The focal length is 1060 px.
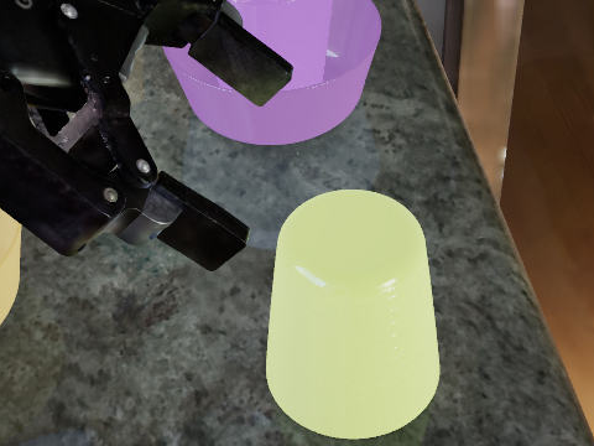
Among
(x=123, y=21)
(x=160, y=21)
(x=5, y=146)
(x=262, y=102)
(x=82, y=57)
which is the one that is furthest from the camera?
(x=262, y=102)

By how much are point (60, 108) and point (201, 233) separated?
6.2cm

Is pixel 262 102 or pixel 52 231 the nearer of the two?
pixel 52 231

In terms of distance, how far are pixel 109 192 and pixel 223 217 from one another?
0.046 metres

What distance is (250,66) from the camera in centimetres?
41.3

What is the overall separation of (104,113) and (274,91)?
0.104 metres

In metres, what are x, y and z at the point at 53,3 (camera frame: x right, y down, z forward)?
(-0.078, -0.070, 0.337)

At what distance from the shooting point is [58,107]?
347 mm

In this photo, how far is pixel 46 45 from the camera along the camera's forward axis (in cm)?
33.4

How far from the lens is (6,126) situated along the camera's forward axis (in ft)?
0.995

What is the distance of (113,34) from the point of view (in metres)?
0.358

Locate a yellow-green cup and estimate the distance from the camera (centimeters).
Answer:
(357, 377), 41.7 centimeters

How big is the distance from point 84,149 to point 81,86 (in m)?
0.020

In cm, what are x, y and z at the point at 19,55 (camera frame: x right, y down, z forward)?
(-8.6, -5.2, 32.5)

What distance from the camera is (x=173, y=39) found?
411 millimetres

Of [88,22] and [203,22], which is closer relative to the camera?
[88,22]

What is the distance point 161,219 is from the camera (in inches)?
13.09

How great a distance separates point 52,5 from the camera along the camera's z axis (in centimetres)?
33.7
